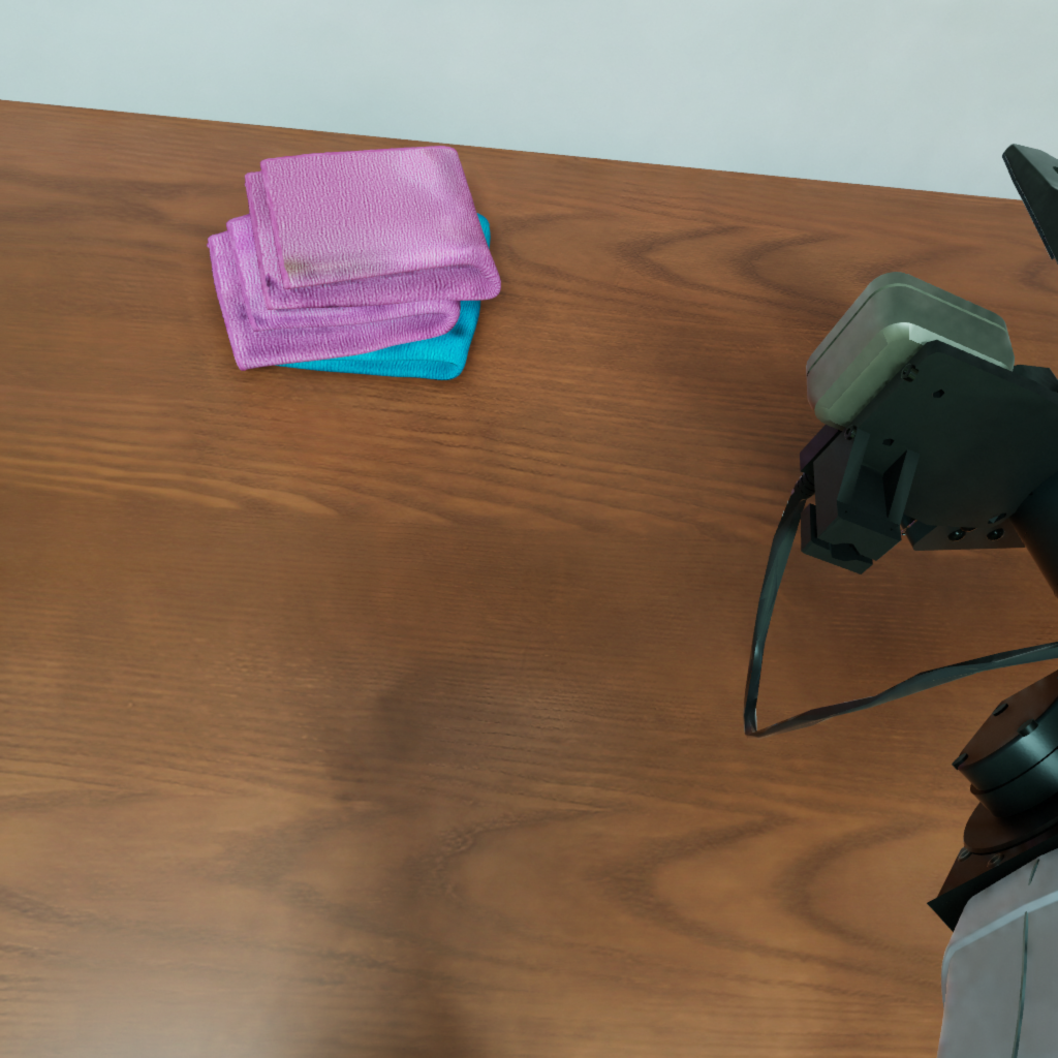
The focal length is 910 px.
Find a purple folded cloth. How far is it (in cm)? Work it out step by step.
Location: (306, 238)
Opposite edges: (253, 233), (479, 222)
Span in the image = √((479 - 253)² + (233 - 222)²) = 226 px
Real span ≈ 15.2 cm
Distance = focal length × real span / span in the image = 910 × 15.2 / 226 = 61.2 cm
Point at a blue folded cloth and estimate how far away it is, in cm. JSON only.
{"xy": [395, 363], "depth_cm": 64.0}
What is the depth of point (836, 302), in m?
0.72
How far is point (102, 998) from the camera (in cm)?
46.3
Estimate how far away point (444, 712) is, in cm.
54.6
